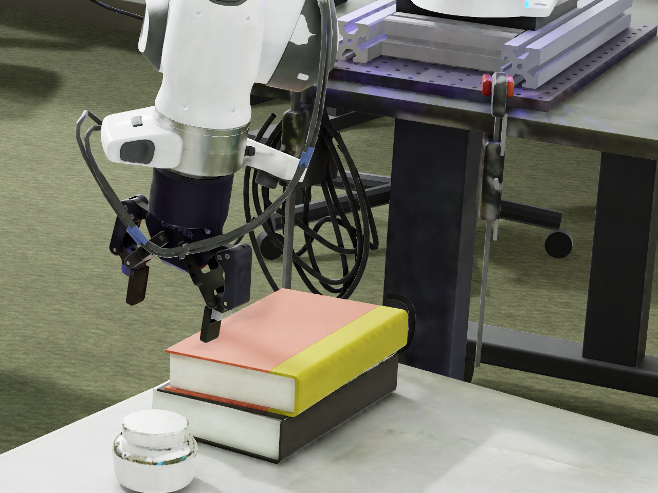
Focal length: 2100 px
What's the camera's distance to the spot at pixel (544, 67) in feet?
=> 7.7 ft
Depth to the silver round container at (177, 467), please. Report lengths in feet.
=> 6.4 ft
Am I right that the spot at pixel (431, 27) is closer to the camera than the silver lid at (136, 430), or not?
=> no
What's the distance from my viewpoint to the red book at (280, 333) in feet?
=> 7.0 ft
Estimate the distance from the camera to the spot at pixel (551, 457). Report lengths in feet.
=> 6.9 ft
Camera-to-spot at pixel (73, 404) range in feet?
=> 11.0 ft
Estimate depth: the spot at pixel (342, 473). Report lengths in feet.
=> 6.7 ft
